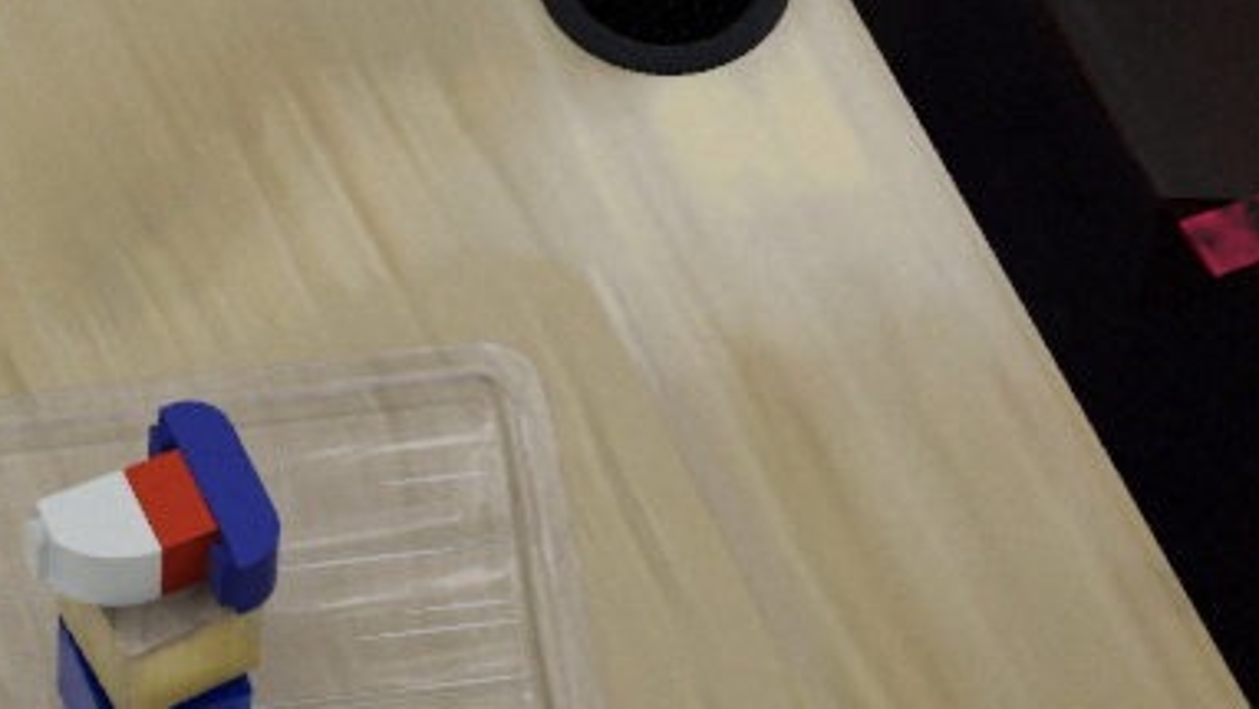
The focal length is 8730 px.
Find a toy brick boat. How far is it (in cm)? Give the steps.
Pixel: (219, 479)
Endpoints: (175, 402), (266, 600)
Apparent span = sqrt((266 - 175)^2 + (600 - 402)^2) = 218 px
True span: about 7.0 cm
Depth = focal length * true span / apparent span = 8730 * 7.0 / 218 = 280.3 cm
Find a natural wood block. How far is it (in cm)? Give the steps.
Pixel: (123, 641)
Endpoints: (82, 654), (259, 637)
Apparent span = sqrt((259 - 82)^2 + (654 - 637)^2) = 178 px
True span: about 5.9 cm
Depth = focal length * true span / apparent span = 8730 * 5.9 / 178 = 289.4 cm
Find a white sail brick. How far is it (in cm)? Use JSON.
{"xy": [117, 555], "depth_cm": 276.7}
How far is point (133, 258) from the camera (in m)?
2.986
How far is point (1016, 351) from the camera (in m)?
2.974
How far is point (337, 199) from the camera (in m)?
3.001
